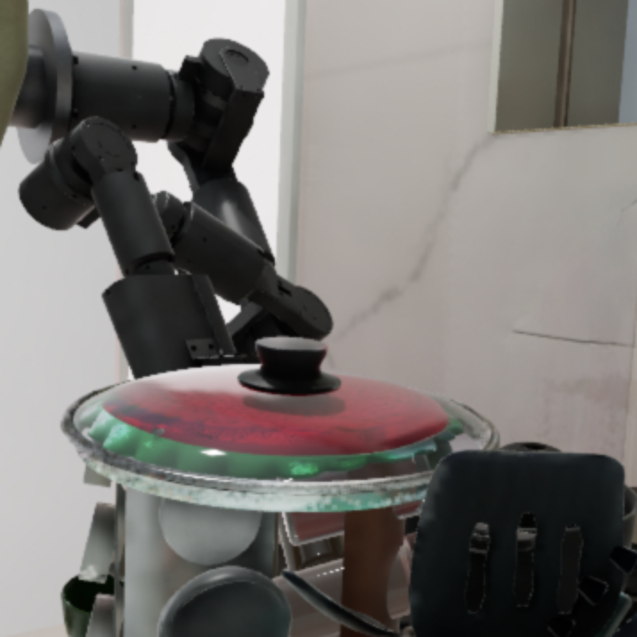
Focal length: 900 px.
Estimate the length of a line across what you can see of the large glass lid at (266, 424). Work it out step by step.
True size ≈ 23.1 cm
Opposite edges: (61, 424), (493, 424)
Size in pixels = 493 − 61 = 432 px
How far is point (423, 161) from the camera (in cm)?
161.9
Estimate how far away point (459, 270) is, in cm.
155.1
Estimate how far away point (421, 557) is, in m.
0.335
